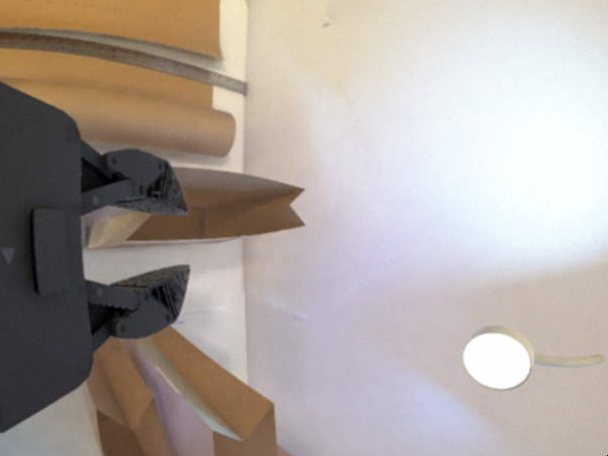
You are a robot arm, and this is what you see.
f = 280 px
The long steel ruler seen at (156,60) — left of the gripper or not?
yes
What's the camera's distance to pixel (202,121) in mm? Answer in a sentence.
The distance from the camera to pixel (202,121) is 424 millimetres.
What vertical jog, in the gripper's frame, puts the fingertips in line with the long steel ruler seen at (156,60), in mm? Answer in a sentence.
The gripper's vertical error to the long steel ruler seen at (156,60), expressed in its own frame, is 331 millimetres up.
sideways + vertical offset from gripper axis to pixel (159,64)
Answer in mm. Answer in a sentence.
For a straight-on approach to pixel (159,64), shift the end effector 182 millimetres to the left and 324 millimetres up.
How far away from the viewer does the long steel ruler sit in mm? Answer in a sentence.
The depth of the long steel ruler is 437 millimetres.
